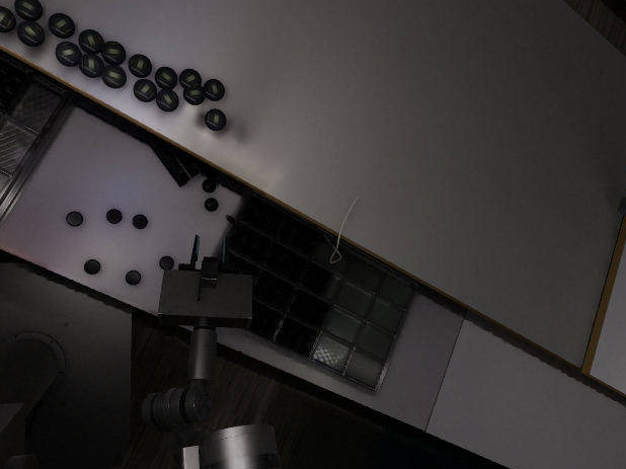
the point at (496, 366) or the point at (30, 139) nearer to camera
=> the point at (30, 139)
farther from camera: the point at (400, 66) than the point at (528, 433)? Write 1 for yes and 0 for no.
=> 0
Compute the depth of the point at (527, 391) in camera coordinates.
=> 1.3 m, roughly.
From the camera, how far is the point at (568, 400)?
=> Depth: 1.4 m.
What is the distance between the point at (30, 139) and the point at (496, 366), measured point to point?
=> About 1.3 m, straight-line.
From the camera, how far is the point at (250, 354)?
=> Depth: 1.0 m.
